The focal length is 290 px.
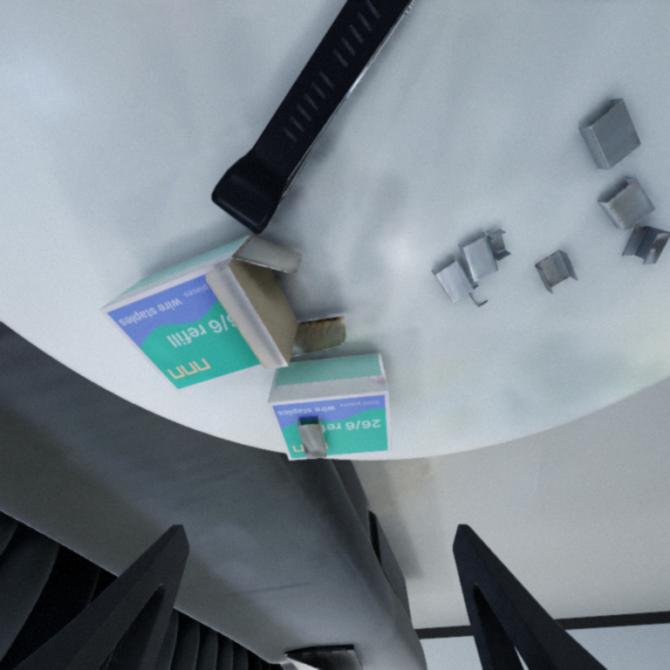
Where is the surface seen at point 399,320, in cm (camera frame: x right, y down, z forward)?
(3.7, -0.8, 16.8)

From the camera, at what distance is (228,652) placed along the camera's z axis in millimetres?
831

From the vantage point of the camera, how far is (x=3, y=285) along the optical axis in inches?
6.13

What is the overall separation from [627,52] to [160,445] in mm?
490

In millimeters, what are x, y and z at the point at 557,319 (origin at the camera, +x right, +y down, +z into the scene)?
(128, -9, 168)

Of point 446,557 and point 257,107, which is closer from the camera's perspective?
point 257,107

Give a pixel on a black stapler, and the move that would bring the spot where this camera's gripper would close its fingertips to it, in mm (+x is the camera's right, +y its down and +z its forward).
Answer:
(321, 95), offset (1, -143, -12)

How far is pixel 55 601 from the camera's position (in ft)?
1.623

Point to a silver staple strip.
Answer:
(457,289)

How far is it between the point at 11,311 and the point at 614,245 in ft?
1.058

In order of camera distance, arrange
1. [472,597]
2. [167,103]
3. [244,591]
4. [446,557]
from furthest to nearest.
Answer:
1. [446,557]
2. [244,591]
3. [167,103]
4. [472,597]

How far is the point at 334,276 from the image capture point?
0.153 m

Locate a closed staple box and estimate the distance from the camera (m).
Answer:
(364, 397), 0.155 m

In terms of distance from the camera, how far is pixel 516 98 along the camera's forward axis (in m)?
0.112

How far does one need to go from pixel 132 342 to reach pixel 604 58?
0.220m

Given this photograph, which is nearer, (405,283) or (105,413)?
(405,283)

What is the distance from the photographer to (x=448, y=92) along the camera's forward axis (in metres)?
0.111

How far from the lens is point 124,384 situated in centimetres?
19.6

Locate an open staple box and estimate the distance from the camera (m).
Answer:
(207, 312), 0.126 m

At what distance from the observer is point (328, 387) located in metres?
0.161

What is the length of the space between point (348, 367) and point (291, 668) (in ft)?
4.732
